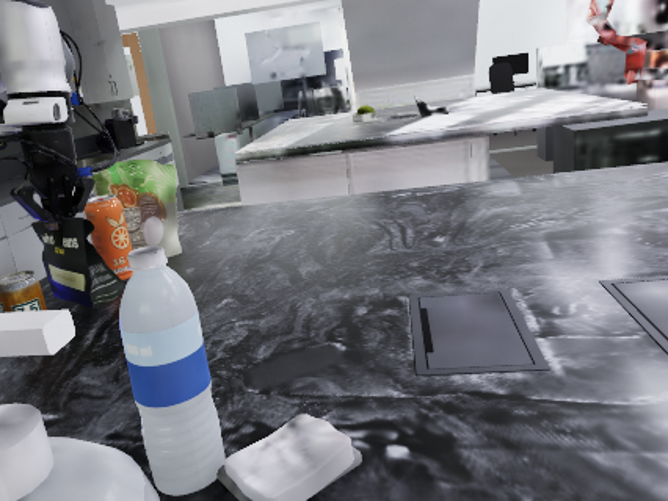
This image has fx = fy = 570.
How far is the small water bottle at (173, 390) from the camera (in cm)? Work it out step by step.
Physical size ≈ 19.0 cm
Edges: (149, 270), (193, 491)
Apparent size = sqrt((193 - 149)^2 + (491 - 270)^2) = 225 px
Depth = focal length * physical size / apparent size = 570 * 19.0 / 225 = 48.1 cm
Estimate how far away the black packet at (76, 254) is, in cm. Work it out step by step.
Physical size ≈ 14.5 cm
Edges: (64, 217), (94, 306)
Apparent size = sqrt((94 - 64)^2 + (306 - 217)^2) = 94 px
Depth = focal length * physical size / apparent size = 570 * 14.5 / 94 = 87.9 cm
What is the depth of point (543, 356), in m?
0.605
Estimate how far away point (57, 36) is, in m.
0.822
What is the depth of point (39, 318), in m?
0.174
